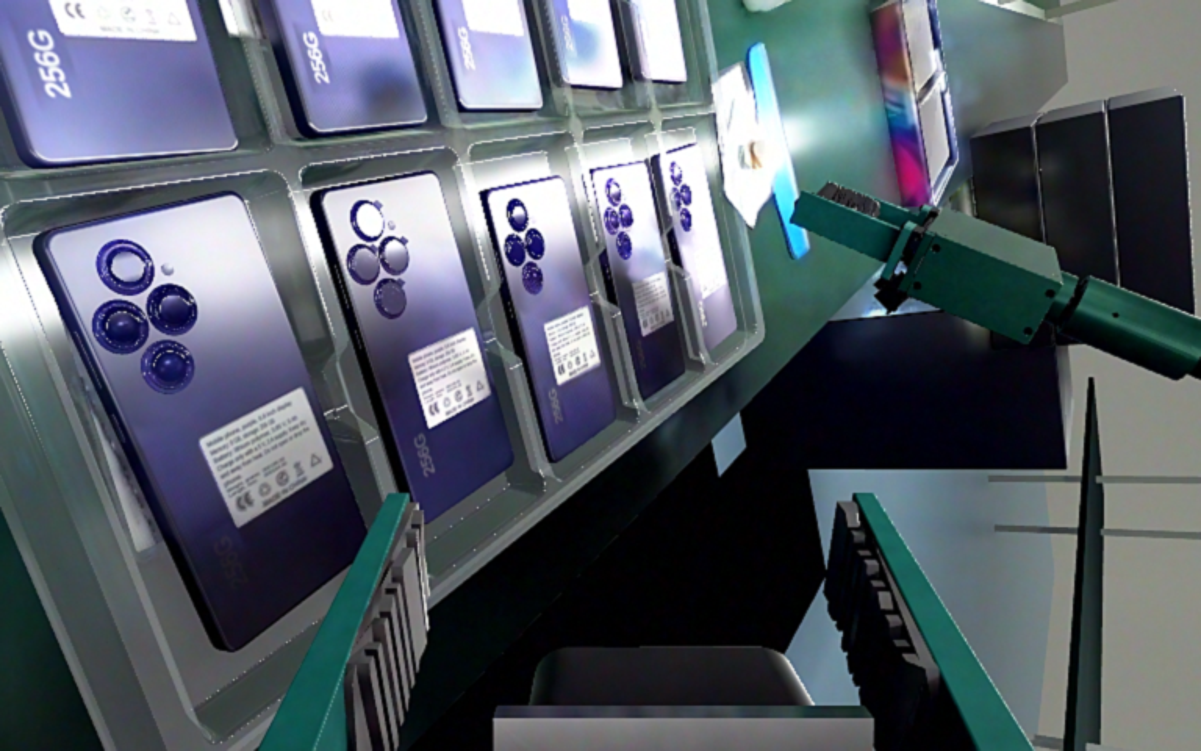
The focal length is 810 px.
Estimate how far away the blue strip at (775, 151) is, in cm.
84.8
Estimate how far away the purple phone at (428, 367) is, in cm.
39.9
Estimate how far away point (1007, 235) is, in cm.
61.1
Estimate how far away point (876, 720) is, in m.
0.132
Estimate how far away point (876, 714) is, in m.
0.132
